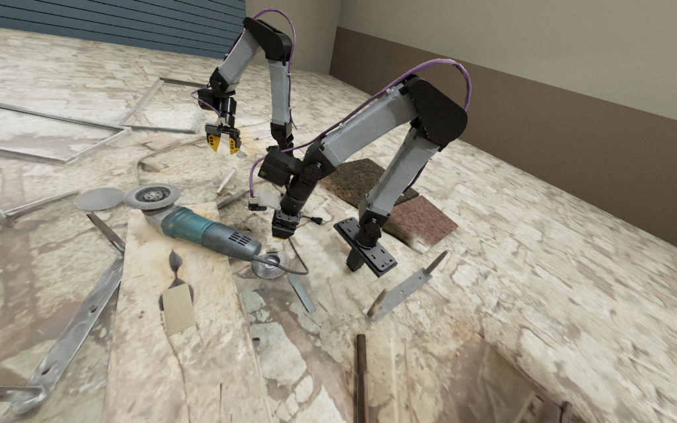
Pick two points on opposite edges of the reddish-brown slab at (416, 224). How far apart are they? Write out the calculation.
Real span ≈ 25.1 cm
Edge pixels: (394, 206), (437, 242)
Span in pixels = √((437 - 394)² + (242 - 206)²) = 56 px
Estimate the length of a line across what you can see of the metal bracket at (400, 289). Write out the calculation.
Real span ≈ 33.5 cm
Edge pixels: (365, 317), (448, 251)
Span in pixels = √((448 - 365)² + (317 - 251)²) = 106 px
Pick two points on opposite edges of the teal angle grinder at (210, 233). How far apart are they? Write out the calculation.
Real span ≈ 5.9 cm
Edge pixels: (206, 248), (215, 221)
Span in pixels = √((215 - 206)² + (248 - 221)²) = 28 px
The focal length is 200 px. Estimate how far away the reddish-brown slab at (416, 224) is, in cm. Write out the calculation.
Distance from the camera = focal length · real span / span in pixels = 200 · 25.1 / 56 = 89.6 cm
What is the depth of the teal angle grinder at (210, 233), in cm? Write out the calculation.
Distance from the camera = focal length · real span / span in pixels = 200 · 5.9 / 28 = 42.1 cm
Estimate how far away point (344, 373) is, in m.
0.470
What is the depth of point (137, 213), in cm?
49.8
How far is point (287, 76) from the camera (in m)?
0.688
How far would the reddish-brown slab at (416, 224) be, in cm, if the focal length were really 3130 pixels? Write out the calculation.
Distance from the camera = focal length · real span / span in pixels = 3130 · 25.1 / 56 = 1402.9 cm
